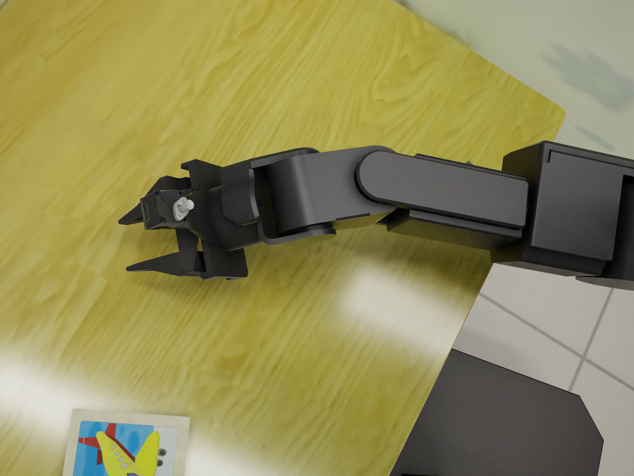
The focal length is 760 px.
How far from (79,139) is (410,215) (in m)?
0.38

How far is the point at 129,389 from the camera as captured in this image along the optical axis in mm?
733

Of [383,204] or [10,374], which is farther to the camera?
[10,374]

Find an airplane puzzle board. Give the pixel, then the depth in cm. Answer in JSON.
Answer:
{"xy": [68, 461], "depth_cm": 70.0}

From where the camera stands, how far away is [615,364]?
65.78 inches

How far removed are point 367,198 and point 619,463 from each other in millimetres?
1273

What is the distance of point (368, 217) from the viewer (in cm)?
62.8

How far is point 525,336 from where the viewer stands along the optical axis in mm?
1644

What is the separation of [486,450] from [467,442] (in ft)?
0.12

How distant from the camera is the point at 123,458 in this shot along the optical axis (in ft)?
2.33

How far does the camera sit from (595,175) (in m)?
0.64

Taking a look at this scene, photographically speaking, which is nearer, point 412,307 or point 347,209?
point 347,209

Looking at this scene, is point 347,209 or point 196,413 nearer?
point 347,209

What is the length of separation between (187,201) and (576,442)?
1025 millimetres

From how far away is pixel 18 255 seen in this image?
0.75 meters

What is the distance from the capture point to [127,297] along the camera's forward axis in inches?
29.80

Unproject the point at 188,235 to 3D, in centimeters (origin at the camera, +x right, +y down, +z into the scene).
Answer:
(-10.8, -0.2, 63.8)

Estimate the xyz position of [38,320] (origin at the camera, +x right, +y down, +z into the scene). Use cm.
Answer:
(-27.0, 8.0, 73.3)
